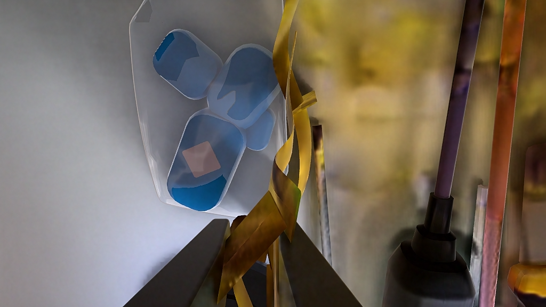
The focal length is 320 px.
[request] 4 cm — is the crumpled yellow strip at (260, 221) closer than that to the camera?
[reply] no
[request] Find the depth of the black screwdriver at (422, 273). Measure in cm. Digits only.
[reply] 12.4
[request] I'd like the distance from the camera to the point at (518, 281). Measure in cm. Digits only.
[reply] 14.1
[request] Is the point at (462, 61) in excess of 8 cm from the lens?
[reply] yes
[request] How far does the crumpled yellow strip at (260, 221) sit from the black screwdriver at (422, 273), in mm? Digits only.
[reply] 88
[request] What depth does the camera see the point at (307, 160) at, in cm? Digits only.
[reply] 13.5
